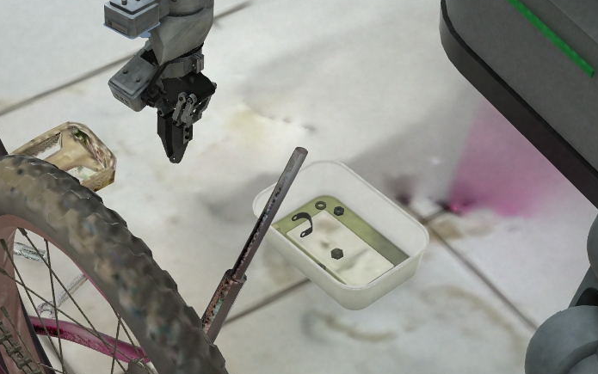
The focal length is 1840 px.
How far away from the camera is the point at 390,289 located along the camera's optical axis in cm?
199.6

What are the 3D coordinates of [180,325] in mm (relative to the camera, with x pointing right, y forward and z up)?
(-79, 1222, -92)

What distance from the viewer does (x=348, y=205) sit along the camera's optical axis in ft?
6.861

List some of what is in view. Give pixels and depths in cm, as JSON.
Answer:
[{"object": "pink bicycle", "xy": [103, 248], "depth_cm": 124.5}]

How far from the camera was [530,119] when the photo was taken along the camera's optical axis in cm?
208.1

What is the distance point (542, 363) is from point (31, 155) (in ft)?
1.798

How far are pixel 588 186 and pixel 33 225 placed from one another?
859 millimetres

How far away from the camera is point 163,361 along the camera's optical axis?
1.222 m

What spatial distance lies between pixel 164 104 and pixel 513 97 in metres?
0.399

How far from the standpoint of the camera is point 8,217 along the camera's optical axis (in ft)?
4.495

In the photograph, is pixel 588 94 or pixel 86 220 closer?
pixel 86 220

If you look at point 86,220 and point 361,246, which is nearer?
point 86,220

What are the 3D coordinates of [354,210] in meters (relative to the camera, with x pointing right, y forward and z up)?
(0.063, 2.085, -0.026)

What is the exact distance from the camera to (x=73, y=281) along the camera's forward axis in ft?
6.606

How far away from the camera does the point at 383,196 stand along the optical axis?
2.039 metres

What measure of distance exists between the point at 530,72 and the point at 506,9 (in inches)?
2.94

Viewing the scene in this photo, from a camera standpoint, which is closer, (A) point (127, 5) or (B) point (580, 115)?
(A) point (127, 5)

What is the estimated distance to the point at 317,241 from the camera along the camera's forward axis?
205.3 centimetres
